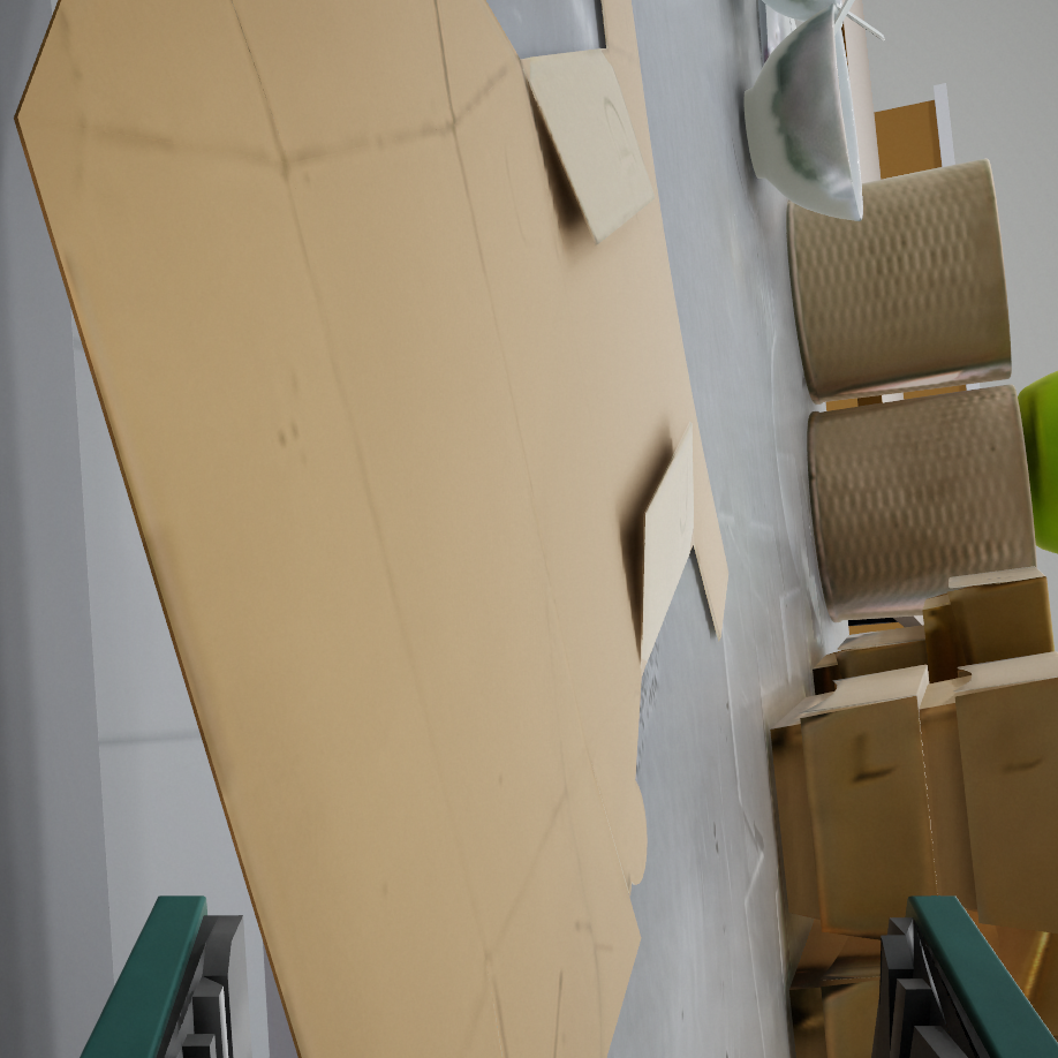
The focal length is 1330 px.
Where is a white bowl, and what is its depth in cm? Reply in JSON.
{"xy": [796, 146], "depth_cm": 61.0}
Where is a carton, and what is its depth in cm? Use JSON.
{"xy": [861, 805], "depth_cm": 48.8}
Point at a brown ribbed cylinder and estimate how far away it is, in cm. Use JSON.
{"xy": [877, 505], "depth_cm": 72.0}
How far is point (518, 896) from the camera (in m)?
0.220
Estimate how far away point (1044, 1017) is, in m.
0.464
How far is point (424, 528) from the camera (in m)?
0.198
